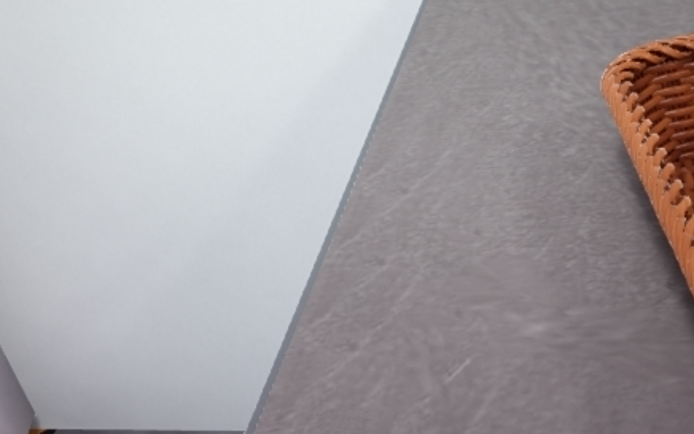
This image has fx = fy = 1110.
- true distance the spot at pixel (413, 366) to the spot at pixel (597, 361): 8.2 cm
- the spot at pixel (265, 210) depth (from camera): 135.7 cm
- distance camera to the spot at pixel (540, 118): 64.9 cm
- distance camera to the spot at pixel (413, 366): 49.7 cm
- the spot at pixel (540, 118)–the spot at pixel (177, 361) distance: 100.5 cm
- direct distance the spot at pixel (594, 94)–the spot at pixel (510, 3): 15.6 cm
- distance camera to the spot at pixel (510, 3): 78.8 cm
